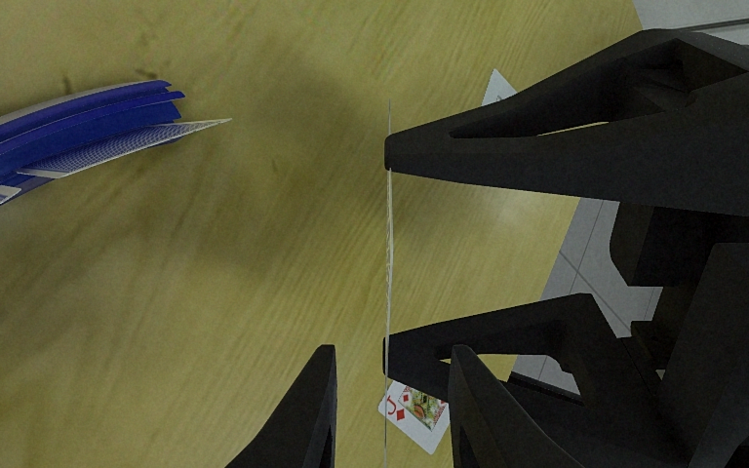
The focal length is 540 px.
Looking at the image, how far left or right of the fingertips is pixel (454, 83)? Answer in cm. 5.8 right
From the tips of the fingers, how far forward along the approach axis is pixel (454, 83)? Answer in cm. 33.6
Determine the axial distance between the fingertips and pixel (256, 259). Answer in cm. 18.2
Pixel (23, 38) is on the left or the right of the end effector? left
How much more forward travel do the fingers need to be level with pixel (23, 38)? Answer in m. 0.159
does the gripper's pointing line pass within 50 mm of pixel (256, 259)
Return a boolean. False
